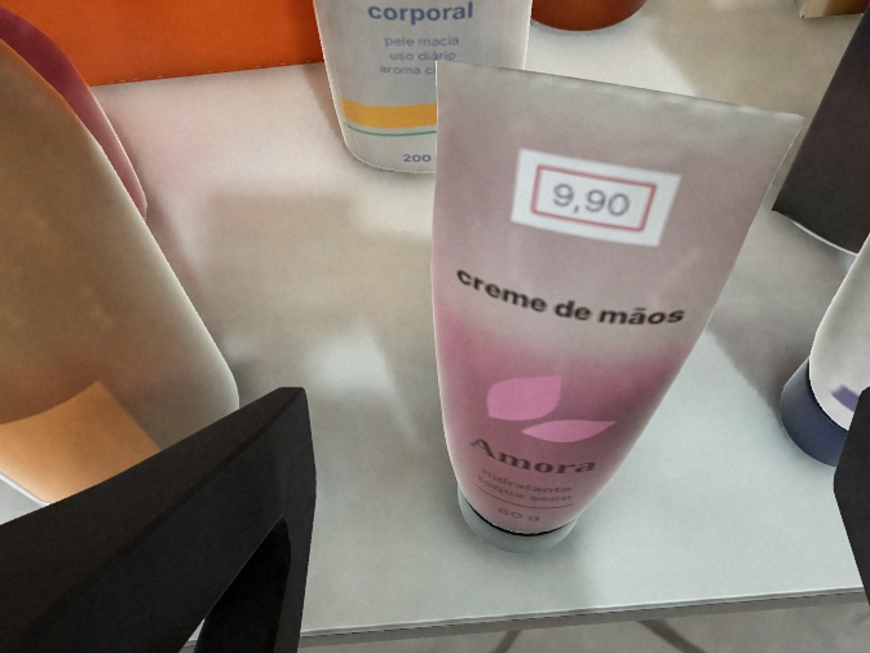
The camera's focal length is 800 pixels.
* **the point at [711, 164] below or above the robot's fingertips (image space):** Above.
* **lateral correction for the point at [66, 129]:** Left.
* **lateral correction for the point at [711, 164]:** Right.
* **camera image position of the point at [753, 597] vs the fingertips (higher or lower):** Lower.
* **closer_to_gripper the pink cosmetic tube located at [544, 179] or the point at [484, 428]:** The pink cosmetic tube located at [544, 179].
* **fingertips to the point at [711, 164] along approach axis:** 2 centimetres.
